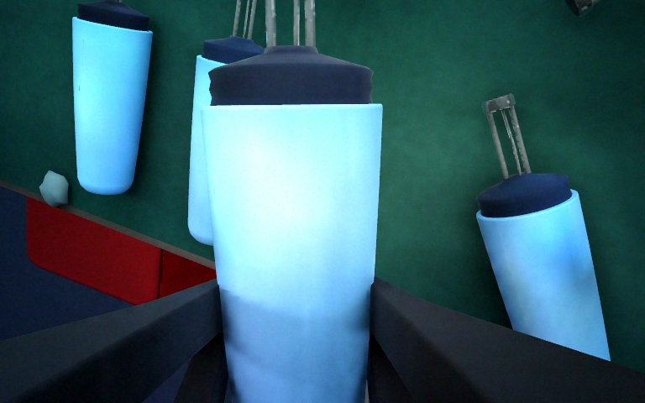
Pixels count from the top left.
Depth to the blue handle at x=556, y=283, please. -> 0.164 metres
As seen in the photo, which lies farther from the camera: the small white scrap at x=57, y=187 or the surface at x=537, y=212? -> the small white scrap at x=57, y=187
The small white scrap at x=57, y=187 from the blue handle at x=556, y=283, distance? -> 0.271 metres
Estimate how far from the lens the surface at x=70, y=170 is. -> 0.286 metres
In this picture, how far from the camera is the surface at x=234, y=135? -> 0.081 metres
